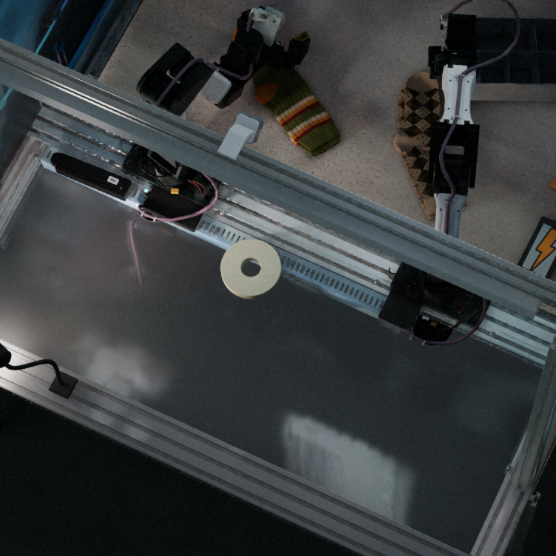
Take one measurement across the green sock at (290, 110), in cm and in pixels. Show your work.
Actual span ~ 9.2 cm
Edges: (278, 121), (311, 93)
Span in pixels = sqrt((311 - 278)**2 + (121 - 93)**2) = 43 px
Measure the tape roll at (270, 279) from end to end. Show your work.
Actual span ~ 12.4 cm
Edges: (220, 268), (281, 268)
Span in pixels = 281 - 220 = 61 px
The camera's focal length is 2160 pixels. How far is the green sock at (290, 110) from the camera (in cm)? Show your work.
Depth = focal length * actual span / span in pixels = 2160 * 9.2 / 43 = 462.1 cm
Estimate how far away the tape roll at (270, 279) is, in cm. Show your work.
Depth = focal length * actual span / span in pixels = 2160 * 12.4 / 61 = 439.1 cm
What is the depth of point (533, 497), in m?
4.339
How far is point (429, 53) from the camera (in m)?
4.370
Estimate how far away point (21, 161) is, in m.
4.484
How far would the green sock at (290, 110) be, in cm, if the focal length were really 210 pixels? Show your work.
Depth = focal length * actual span / span in pixels = 210 * 9.2 / 43 = 44.9 cm
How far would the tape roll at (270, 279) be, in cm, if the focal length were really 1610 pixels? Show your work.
Depth = focal length * actual span / span in pixels = 1610 * 12.4 / 61 = 327.3 cm
